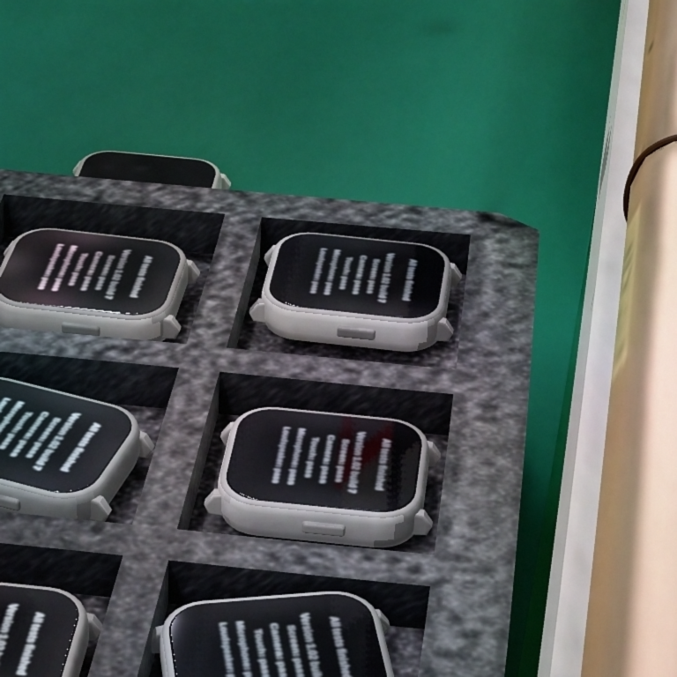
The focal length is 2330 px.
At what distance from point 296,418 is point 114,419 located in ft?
0.143

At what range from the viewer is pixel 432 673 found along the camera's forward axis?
0.490m

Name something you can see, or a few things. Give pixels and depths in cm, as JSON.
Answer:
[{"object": "smartwatch", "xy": [262, 467], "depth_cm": 54.4}]

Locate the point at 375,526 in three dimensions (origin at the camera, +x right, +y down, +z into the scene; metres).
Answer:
(0.008, 0.043, 0.533)

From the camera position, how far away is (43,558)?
520 mm

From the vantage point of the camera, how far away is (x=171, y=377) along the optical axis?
22.64 inches

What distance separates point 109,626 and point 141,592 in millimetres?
12

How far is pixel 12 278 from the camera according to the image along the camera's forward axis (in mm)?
602

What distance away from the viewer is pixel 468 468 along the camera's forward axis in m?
0.546

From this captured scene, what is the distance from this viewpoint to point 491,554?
52.1cm

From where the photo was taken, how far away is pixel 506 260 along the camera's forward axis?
617mm

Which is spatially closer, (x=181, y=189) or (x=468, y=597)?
(x=468, y=597)

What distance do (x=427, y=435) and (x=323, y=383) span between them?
0.096 feet

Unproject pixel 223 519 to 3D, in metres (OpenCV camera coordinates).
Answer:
(-0.027, 0.043, 0.547)

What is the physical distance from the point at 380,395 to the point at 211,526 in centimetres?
5.6

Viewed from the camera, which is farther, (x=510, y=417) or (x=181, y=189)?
(x=181, y=189)

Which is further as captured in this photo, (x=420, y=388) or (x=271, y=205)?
(x=271, y=205)

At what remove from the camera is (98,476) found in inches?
21.22
